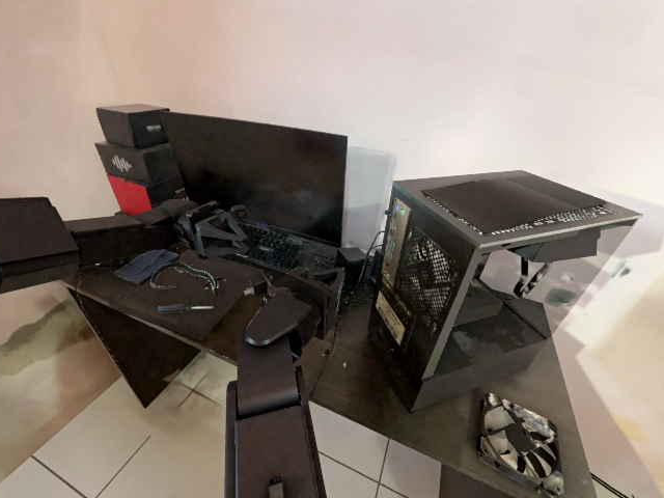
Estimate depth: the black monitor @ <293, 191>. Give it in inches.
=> 30
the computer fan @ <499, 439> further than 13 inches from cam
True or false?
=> True
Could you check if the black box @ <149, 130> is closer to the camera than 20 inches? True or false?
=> False
